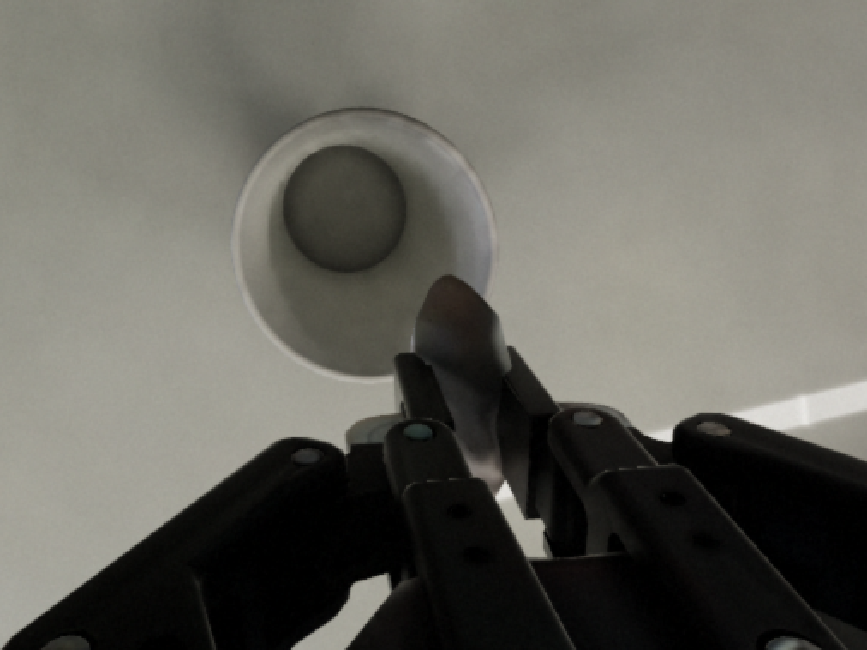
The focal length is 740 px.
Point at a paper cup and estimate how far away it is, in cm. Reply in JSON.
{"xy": [350, 263], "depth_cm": 35.3}
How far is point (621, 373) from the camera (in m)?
0.382
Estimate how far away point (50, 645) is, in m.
0.078
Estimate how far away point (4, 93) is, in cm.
33.2
